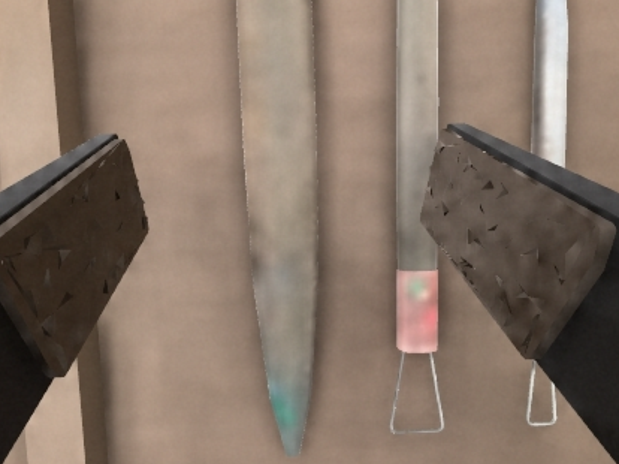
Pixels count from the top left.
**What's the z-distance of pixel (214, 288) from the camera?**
13.3cm.

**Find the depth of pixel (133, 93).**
12.5cm.

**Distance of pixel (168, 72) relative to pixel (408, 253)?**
11.6cm.

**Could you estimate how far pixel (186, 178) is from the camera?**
12.9cm.

